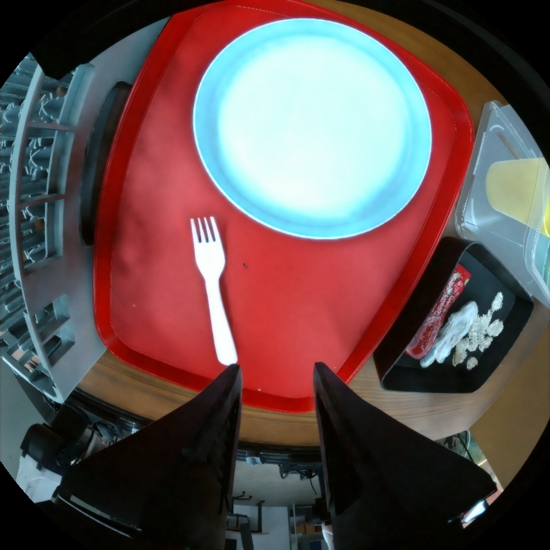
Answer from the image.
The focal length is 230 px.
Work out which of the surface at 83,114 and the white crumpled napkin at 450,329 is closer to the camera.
the surface at 83,114
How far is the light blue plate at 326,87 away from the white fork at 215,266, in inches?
~7 inches
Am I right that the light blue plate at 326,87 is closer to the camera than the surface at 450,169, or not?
yes
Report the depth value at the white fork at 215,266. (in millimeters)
~191 millimeters
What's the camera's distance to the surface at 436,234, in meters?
~0.17 meters
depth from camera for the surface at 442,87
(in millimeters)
~120 millimeters
